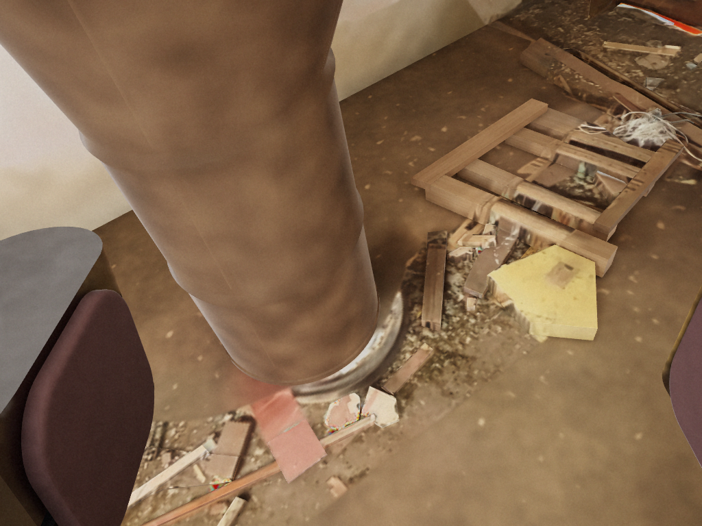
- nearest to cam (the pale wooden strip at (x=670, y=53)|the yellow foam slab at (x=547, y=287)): The yellow foam slab.
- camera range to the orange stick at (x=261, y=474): 962 mm.
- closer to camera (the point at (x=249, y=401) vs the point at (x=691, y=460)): The point at (x=691, y=460).
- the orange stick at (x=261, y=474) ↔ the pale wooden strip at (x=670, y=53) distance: 1756 mm.
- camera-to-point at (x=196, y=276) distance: 837 mm.
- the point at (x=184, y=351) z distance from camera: 1192 mm.
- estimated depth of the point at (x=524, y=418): 965 mm.
